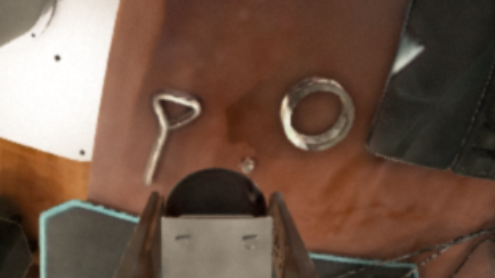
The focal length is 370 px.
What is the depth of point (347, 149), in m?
0.238
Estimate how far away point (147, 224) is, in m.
0.158
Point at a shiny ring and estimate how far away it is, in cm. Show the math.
Pixel: (334, 139)
Edges: (284, 130), (349, 97)
Apparent size = sqrt((349 - 284)^2 + (130 - 97)^2) = 73 px
Actual size ≈ 4.4 cm
Distance = focal length * actual size / apparent size = 370 * 4.4 / 73 = 22.3 cm
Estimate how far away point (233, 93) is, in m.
0.224
